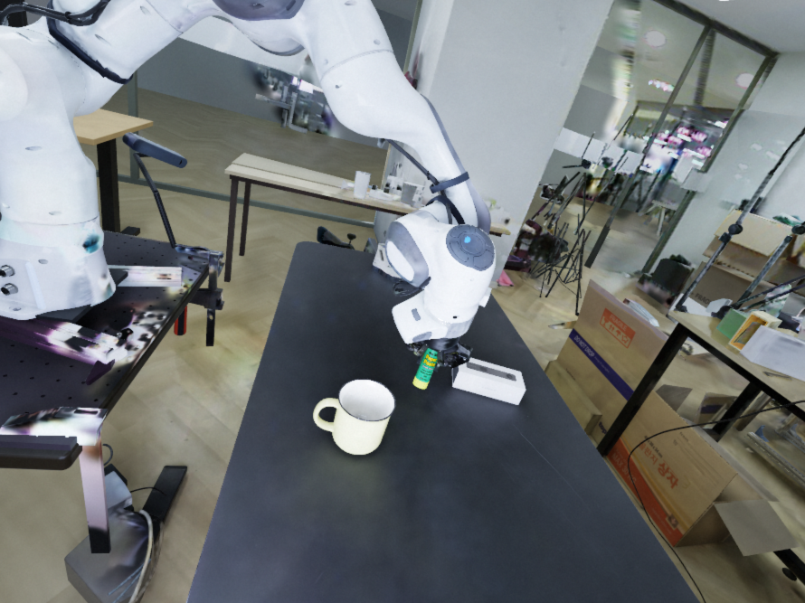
### What is the width of the yellow mug, in inches? Roughly is fine. Use a full sentence.
The yellow mug has a width of 5 inches.

### In this picture, how far from the camera is the yellow mug, in inches? Roughly is fine. Use a full sentence.
Relative to the camera, the yellow mug sits at a depth of 27 inches.

